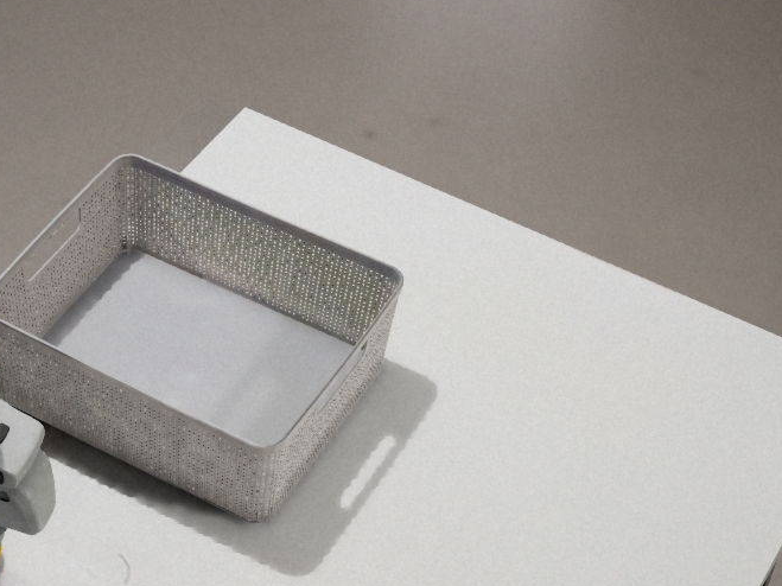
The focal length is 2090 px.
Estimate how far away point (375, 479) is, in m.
2.04
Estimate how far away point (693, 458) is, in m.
2.09
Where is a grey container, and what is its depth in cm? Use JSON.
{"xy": [141, 330], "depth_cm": 216.5}
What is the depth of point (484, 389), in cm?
214.0
